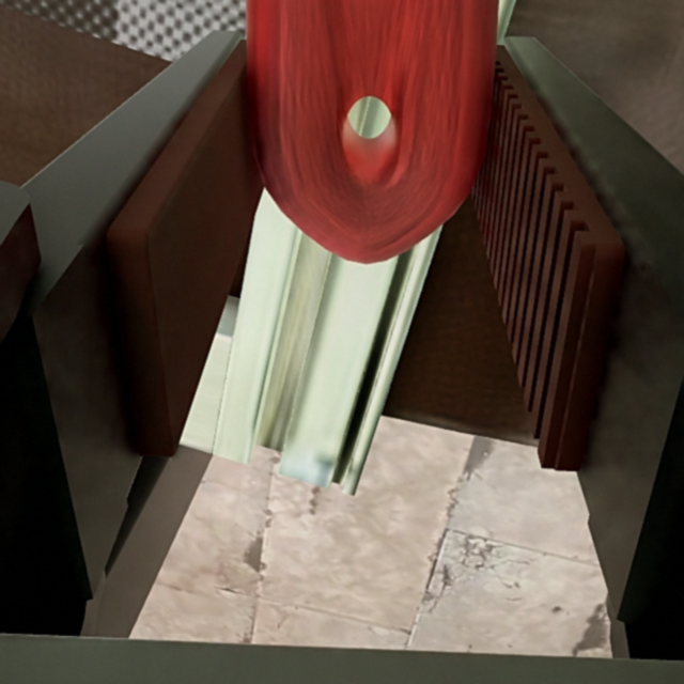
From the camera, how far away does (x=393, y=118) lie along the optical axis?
0.103m

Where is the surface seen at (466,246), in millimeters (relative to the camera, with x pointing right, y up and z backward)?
(31, 24, -204)

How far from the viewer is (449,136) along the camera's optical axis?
10.2 cm

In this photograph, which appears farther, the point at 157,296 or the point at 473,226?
the point at 473,226

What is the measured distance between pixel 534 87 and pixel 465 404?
144 millimetres

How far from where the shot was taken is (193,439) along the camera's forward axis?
0.228 metres

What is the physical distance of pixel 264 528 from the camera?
1.481 m

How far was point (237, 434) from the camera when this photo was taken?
224mm

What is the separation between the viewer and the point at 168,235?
66 millimetres

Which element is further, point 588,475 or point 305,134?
point 305,134

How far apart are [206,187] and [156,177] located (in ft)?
0.039

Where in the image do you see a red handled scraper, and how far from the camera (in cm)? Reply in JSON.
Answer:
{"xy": [444, 71], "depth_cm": 9.7}

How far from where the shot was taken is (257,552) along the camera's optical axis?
1520 mm

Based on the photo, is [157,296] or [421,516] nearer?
[157,296]

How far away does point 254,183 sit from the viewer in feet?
0.377

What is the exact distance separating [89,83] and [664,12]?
13.1cm

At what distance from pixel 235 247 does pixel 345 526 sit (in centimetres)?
138.4

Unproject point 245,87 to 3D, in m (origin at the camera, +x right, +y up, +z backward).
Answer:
(-0.012, 0.032, -0.104)
